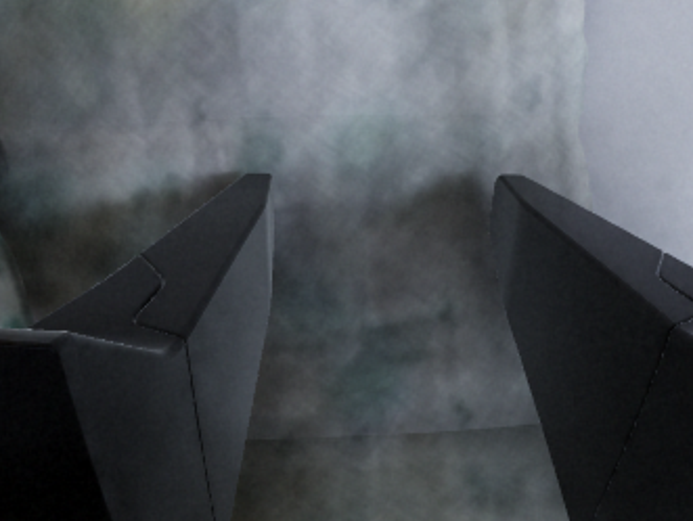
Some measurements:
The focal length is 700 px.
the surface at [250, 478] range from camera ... 12 centimetres
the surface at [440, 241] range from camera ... 12 centimetres
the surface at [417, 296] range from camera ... 12 centimetres
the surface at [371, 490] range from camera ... 11 centimetres
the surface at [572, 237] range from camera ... 8 centimetres
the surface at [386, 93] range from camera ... 11 centimetres
